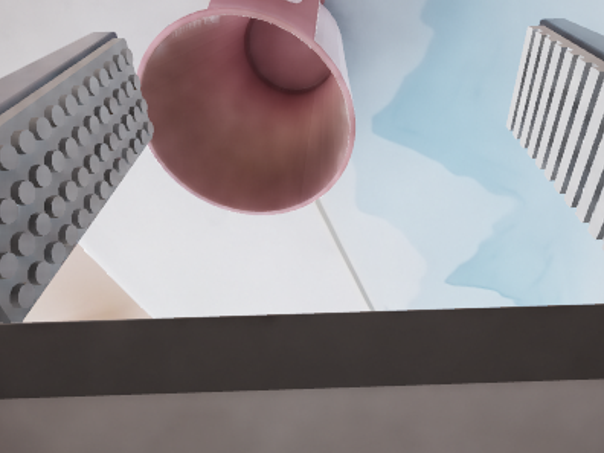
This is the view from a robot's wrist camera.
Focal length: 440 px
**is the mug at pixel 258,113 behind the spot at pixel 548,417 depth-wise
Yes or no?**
yes

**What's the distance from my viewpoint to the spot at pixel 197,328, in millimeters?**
The camera is 27 mm from the spot at pixel 197,328.

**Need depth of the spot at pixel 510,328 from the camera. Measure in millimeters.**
The spot at pixel 510,328 sits about 25 mm away.

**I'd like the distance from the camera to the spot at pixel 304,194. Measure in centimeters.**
Roughly 16.8 cm.

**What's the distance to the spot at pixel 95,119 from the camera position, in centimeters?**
The camera is 7.5 cm from the spot at pixel 95,119.

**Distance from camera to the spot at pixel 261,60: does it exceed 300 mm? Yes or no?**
no

